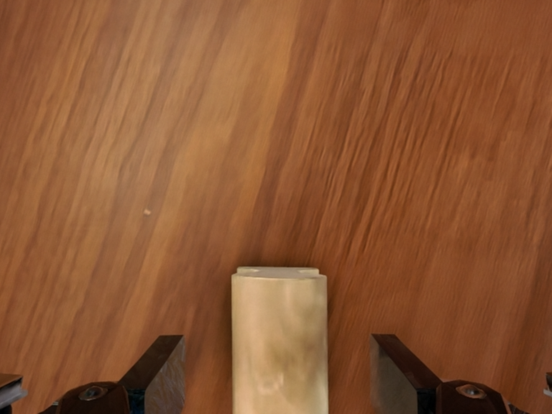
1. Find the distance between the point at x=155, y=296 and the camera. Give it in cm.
15.2 centimeters
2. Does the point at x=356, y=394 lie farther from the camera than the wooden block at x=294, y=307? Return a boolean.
true
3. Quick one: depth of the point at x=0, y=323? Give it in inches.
6.0 inches
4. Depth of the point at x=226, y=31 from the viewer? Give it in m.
0.153 meters
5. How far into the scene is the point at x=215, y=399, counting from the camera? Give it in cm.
15.2 centimeters
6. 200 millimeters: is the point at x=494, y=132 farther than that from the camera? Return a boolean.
false
